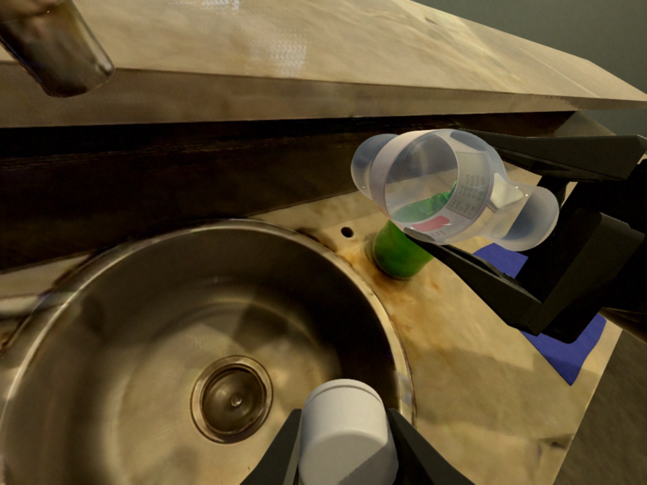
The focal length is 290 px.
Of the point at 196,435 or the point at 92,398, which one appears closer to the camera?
the point at 92,398

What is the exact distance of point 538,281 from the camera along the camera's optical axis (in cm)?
16.2

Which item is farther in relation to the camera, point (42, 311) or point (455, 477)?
point (42, 311)

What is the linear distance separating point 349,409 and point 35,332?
1.026ft

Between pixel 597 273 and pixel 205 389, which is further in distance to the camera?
pixel 205 389

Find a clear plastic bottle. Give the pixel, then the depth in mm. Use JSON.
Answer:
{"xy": [438, 198], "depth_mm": 141}

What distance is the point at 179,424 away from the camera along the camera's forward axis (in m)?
0.374

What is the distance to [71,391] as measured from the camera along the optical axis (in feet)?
1.010

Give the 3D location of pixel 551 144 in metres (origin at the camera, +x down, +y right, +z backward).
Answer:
(-0.048, 0.112, -0.142)

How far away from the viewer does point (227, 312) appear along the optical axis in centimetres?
47.8

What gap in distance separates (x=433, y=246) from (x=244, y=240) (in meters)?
0.301

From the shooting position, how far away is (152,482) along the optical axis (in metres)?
0.332

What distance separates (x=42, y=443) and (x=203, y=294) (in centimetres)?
23.6

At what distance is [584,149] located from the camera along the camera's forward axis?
0.449 feet

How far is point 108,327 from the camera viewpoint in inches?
13.85

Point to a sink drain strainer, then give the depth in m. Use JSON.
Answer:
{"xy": [229, 396], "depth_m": 0.406}

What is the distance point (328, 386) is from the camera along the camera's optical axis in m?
0.102

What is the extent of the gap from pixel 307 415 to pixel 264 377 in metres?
0.385

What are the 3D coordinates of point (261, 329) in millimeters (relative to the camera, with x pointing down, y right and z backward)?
(144, -103, -481)
